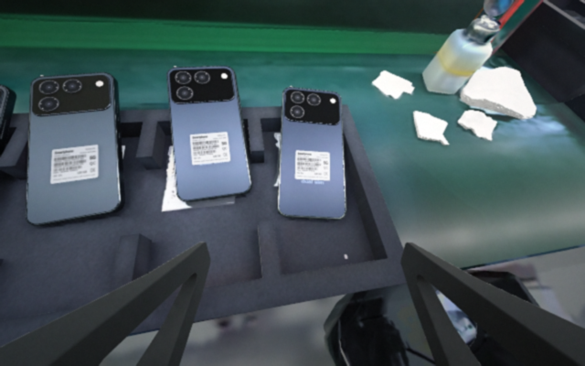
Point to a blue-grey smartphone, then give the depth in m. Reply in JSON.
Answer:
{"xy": [203, 155], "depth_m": 0.235}

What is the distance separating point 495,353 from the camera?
1.559 feet

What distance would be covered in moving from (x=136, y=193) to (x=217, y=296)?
0.469 ft

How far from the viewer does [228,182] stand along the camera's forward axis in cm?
23.3

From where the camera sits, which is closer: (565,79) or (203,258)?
(203,258)

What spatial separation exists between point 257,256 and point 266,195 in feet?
0.219

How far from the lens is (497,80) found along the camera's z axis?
389mm

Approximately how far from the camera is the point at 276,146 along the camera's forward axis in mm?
279

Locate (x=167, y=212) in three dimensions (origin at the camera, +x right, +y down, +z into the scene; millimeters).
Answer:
(-128, 31, 222)

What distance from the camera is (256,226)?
0.742 ft

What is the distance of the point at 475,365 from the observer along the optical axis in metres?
0.077

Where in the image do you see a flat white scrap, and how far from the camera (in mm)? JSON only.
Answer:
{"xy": [385, 80], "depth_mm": 379}

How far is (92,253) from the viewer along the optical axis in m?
0.196

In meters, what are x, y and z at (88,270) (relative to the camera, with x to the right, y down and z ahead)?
(-0.180, 0.077, 0.190)

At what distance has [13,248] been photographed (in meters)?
0.191

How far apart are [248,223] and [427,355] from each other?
531 mm

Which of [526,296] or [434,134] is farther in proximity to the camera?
[526,296]

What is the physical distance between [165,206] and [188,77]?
0.490ft

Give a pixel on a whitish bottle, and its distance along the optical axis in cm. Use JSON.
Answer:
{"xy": [451, 69], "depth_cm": 34.5}

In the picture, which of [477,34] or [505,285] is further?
[505,285]
